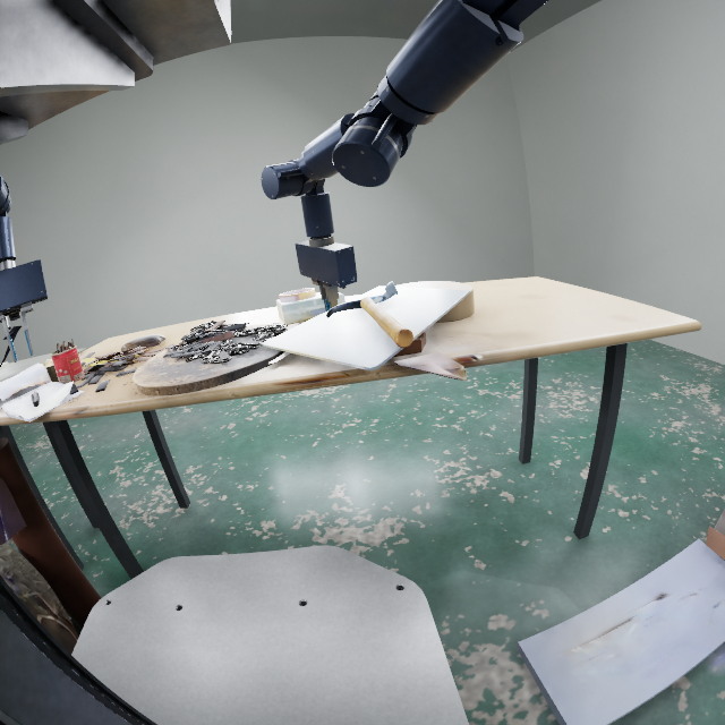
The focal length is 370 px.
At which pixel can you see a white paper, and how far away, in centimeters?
[22,402], 51.6 centimeters

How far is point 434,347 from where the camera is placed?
55.5 cm

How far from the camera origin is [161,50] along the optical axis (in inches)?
7.81

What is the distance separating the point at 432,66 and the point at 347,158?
15.6 cm

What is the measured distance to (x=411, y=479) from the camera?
1.350m

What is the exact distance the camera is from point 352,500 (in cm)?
127.8

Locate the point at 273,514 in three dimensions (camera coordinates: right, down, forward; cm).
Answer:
(-31.6, 54.2, 123.4)

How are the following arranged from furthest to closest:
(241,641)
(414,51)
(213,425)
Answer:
(213,425), (241,641), (414,51)

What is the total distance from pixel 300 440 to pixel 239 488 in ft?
1.379

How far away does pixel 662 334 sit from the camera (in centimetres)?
50.9

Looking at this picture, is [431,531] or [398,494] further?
[398,494]

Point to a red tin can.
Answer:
[66,369]

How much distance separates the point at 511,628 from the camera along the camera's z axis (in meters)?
0.694

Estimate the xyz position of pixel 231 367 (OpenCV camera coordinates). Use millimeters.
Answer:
(-195, 8, 535)

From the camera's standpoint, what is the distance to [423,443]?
1.583 metres

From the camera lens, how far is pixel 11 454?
60.1 cm

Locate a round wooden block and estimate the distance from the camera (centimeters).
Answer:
(150, 374), 56.0 centimeters

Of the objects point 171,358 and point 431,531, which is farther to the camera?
point 431,531

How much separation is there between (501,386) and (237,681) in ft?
6.401

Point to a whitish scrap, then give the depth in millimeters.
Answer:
(427, 363), 485 millimeters

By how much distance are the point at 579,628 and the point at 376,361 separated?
2.622 ft
